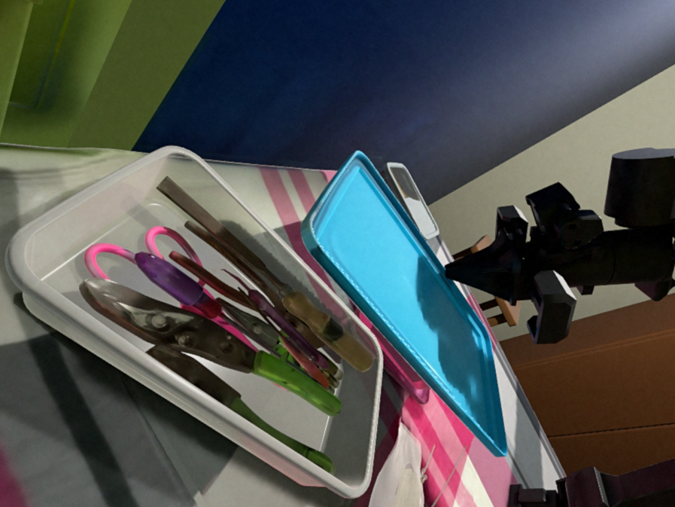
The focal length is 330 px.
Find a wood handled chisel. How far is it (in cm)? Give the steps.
Pixel: (338, 338)
Opposite edges: (160, 182), (370, 367)
Size in pixels = √((370 - 160)² + (367 - 182)²) = 280 px
True size ≈ 25.4 cm
Depth = focal length × true size / size in pixels = 330 × 25.4 / 280 = 29.9 cm
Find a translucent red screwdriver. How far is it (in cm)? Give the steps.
Pixel: (322, 378)
Opposite edges: (238, 289), (328, 386)
Size in pixels = √((328 - 238)² + (386 - 289)²) = 132 px
True size ≈ 12.9 cm
Depth = focal length × true size / size in pixels = 330 × 12.9 / 132 = 32.2 cm
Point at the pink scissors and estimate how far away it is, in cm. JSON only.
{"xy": [98, 274], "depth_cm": 22.3}
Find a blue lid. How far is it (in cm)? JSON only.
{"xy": [356, 213], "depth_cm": 27.7}
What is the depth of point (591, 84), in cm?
110.0
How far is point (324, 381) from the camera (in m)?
0.324
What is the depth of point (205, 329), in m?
0.252
